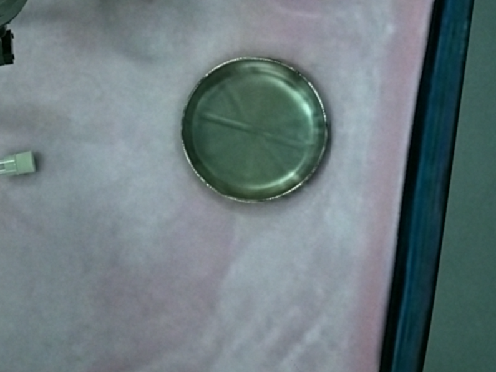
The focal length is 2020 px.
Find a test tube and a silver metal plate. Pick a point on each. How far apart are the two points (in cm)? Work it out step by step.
Test tube: at (26, 161), depth ≈ 189.6 cm
Silver metal plate: at (267, 103), depth ≈ 192.9 cm
Gap across the image ≈ 23.3 cm
Depth gap = 192.9 - 189.6 = 3.3 cm
Total distance = √(gap across the image² + depth gap²) = √(23.3² + 3.3²) = 23.5 cm
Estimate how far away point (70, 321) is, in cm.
189.8
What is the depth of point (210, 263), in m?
1.909
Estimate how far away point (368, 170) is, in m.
1.917
